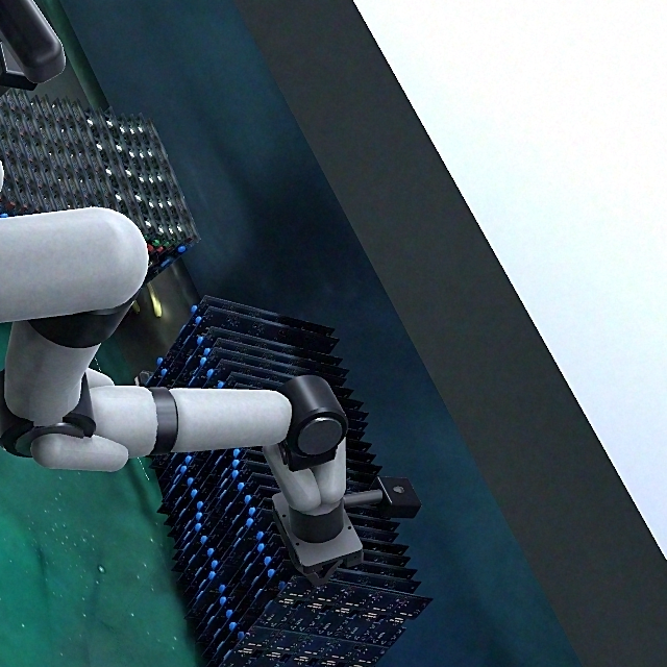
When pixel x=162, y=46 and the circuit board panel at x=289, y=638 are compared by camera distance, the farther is pixel x=162, y=46.
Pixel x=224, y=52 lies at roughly three hundred twenty-three centimetres from the camera.
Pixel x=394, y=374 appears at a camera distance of two hundred ninety-six centimetres.
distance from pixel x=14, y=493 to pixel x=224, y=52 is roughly one hundred nine centimetres
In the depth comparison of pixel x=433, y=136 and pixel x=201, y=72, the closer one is pixel x=433, y=136.
